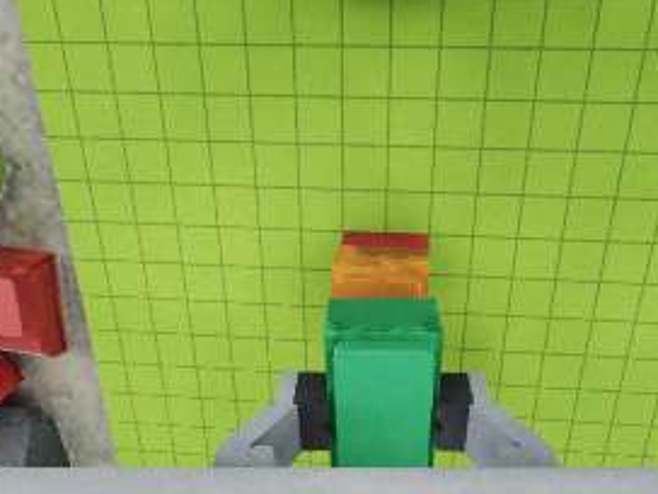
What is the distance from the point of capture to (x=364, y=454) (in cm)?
15.7

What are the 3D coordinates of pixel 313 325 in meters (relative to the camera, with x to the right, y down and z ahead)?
(-0.005, 0.034, 0.230)

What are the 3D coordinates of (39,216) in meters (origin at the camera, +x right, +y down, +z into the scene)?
(-0.118, -0.011, 0.245)

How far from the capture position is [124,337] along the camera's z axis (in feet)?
0.810

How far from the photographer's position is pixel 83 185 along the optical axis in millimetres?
227

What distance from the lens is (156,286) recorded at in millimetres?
236

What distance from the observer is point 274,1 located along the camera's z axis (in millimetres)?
195

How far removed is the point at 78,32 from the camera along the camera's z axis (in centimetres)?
20.9

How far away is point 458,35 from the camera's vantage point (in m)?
0.188

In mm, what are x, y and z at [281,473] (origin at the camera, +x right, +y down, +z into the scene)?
(-10, 49, 117)

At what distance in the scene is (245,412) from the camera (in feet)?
0.820

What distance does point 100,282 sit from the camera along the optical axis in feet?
0.786
